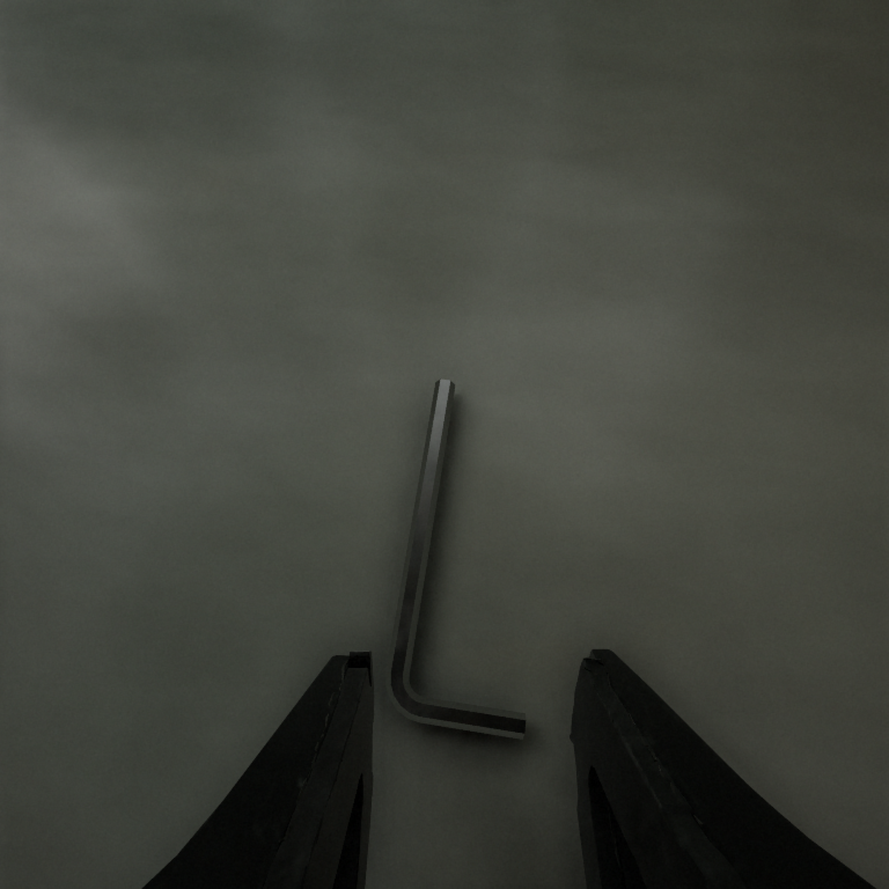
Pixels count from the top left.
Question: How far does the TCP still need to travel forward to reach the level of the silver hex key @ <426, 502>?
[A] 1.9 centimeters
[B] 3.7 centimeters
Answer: [B] 3.7 centimeters

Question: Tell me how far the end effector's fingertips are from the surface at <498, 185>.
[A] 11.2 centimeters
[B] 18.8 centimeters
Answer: [A] 11.2 centimeters

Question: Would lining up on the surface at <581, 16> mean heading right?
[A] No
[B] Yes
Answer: [B] Yes

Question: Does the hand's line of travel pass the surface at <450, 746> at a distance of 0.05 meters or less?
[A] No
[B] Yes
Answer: [B] Yes

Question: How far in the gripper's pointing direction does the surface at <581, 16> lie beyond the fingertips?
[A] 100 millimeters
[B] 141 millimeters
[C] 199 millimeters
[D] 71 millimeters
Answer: [B] 141 millimeters

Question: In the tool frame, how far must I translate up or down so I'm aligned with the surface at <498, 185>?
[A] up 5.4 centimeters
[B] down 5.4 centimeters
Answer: [A] up 5.4 centimeters

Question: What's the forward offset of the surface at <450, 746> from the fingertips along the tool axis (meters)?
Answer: 0.009 meters

